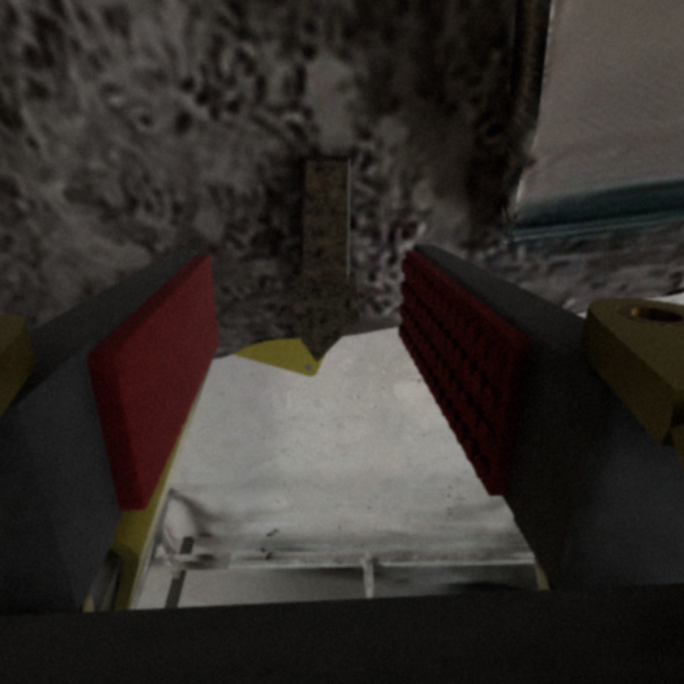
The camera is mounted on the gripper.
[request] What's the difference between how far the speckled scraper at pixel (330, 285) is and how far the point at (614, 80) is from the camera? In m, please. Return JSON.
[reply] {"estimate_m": 0.050}
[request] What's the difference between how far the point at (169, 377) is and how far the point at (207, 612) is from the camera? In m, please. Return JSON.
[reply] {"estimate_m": 0.047}
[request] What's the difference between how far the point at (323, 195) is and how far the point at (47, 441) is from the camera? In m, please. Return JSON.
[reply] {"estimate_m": 0.101}
